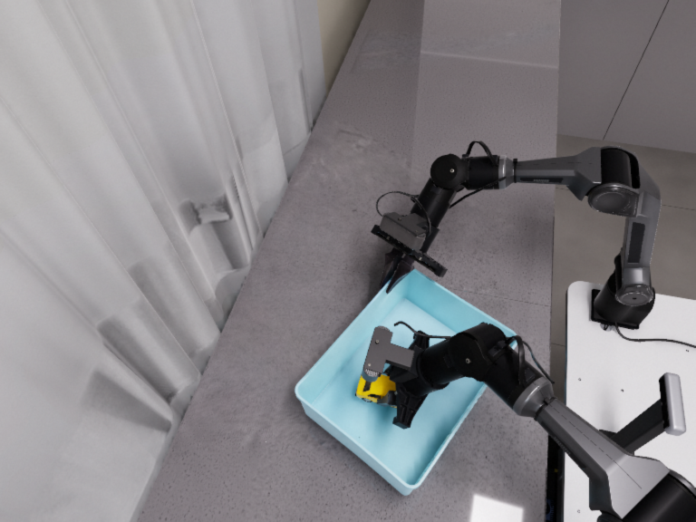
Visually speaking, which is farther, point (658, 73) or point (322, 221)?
point (658, 73)

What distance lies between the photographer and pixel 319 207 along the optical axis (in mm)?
1174

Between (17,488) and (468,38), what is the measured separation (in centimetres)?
154.9

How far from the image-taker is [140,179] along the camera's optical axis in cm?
76.1

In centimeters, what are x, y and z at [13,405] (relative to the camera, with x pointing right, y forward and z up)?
(-35.4, 53.1, -15.3)

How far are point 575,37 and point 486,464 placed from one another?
1941 mm

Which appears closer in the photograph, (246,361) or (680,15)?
(246,361)

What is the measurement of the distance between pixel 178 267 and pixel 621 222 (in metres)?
1.988

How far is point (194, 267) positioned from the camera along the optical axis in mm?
962

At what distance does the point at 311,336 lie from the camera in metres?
0.981

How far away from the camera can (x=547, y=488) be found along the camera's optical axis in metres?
1.438

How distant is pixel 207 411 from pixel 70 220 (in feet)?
1.540

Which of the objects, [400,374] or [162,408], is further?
[162,408]

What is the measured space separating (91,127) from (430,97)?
3.337 ft

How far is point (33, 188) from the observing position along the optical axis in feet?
1.683

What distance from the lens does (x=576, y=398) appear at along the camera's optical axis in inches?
38.92

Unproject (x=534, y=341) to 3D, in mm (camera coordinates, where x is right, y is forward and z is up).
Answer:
(353, 953, -152)

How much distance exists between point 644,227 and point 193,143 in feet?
2.476

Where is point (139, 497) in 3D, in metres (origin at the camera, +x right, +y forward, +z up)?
(-0.342, 0.822, -0.386)

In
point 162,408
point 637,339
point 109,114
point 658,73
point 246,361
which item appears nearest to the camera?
point 109,114

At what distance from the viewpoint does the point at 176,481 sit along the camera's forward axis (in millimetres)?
838

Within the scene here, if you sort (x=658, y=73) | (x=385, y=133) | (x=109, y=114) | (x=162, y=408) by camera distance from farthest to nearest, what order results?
(x=658, y=73) > (x=385, y=133) > (x=162, y=408) > (x=109, y=114)

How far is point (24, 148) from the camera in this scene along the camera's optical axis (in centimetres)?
48.2
